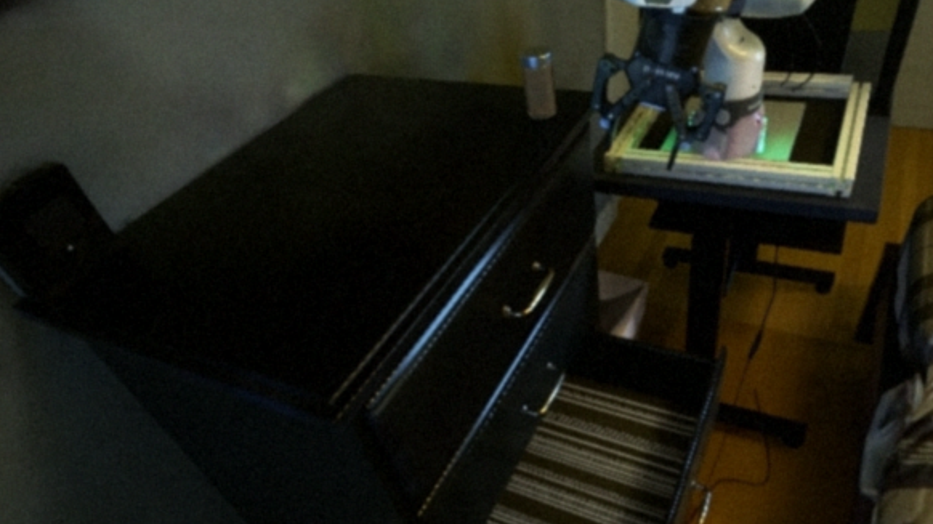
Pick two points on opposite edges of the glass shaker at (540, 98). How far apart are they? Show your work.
Actual span ≈ 7.2 cm
Edge pixels: (537, 67), (543, 118)
Span in pixels = √((543 − 537)² + (118 − 67)²) = 51 px
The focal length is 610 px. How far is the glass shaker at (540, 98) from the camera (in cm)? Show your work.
Depth = focal length × actual span ÷ span in pixels = 610 × 7.2 ÷ 51 = 86.1 cm
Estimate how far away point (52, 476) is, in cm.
81.2
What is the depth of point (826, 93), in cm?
145.4
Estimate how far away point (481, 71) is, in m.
1.53
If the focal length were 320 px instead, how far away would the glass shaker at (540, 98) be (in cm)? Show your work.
Depth = focal length × actual span ÷ span in pixels = 320 × 7.2 ÷ 51 = 45.2 cm
